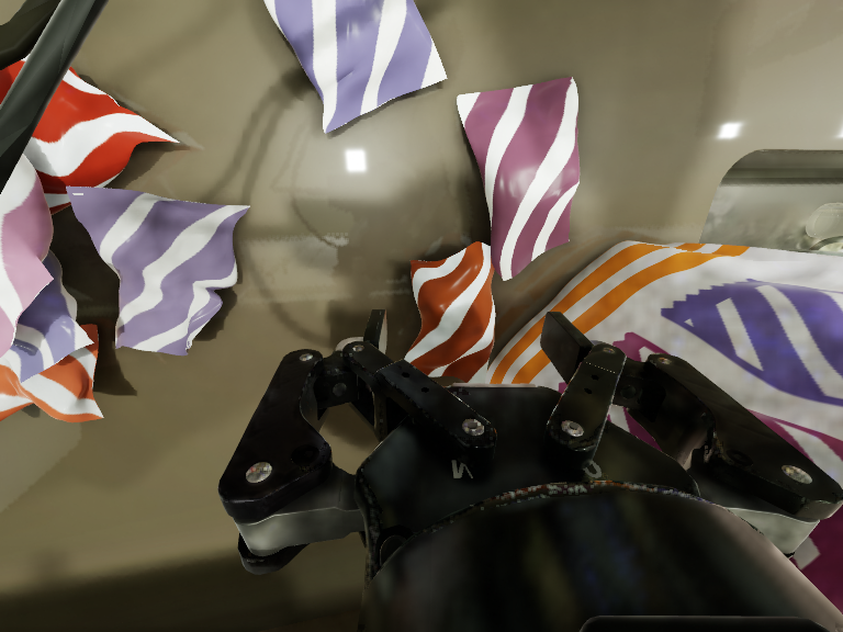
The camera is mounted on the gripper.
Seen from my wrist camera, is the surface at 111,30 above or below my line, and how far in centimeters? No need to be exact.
Up 14 cm
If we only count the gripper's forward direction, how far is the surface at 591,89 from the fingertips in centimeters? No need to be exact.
Approximately 8 cm
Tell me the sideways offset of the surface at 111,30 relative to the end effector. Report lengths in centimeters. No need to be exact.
Left 18 cm
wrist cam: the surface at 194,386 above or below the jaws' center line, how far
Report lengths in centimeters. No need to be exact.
Down 7 cm
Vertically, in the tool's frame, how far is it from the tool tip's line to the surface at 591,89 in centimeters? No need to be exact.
Up 13 cm
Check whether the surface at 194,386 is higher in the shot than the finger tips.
No
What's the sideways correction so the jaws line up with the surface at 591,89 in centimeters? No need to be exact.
Right 9 cm
